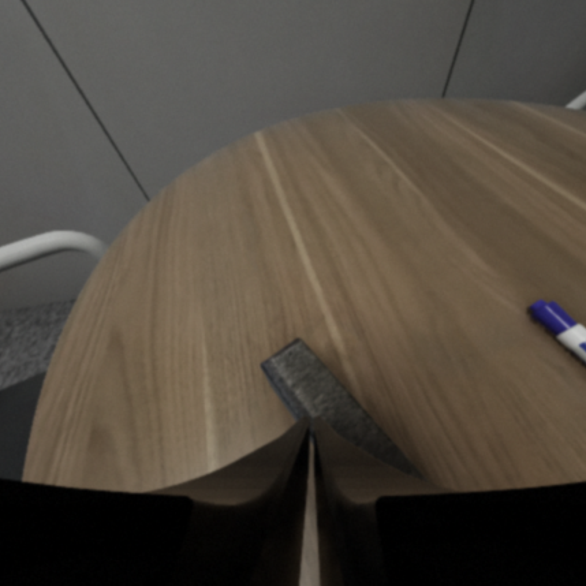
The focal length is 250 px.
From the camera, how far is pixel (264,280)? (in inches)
I'd say 10 inches.
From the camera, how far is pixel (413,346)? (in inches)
I'd say 7 inches.
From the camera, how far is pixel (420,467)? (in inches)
I'd say 5 inches.
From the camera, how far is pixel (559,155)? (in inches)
I'd say 14 inches.
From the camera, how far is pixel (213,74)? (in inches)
I'd say 29 inches.
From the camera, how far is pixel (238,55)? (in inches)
I'd say 28 inches.
